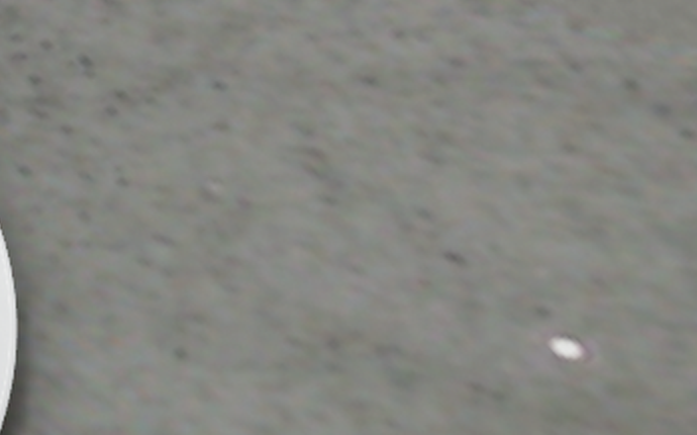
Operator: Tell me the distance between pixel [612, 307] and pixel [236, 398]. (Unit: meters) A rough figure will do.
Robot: 0.1m
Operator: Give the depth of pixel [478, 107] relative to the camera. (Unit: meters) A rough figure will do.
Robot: 1.2m
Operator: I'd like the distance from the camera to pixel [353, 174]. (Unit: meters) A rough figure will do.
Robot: 1.2m
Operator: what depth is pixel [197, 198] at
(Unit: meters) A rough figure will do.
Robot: 1.2m
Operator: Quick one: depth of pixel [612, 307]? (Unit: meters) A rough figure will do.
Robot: 1.2m
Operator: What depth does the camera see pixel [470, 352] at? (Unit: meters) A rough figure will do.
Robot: 1.2m
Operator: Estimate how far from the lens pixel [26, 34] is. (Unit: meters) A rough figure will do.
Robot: 1.2m
